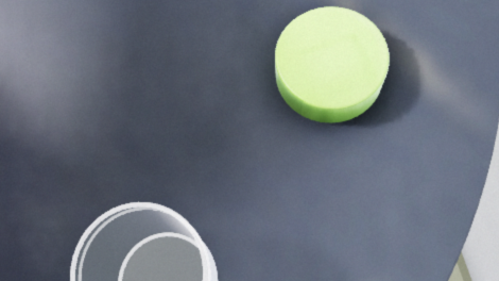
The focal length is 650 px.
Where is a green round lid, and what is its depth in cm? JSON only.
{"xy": [325, 66], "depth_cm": 28.6}
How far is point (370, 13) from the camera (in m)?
0.316
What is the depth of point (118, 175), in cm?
30.8
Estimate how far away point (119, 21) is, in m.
0.336
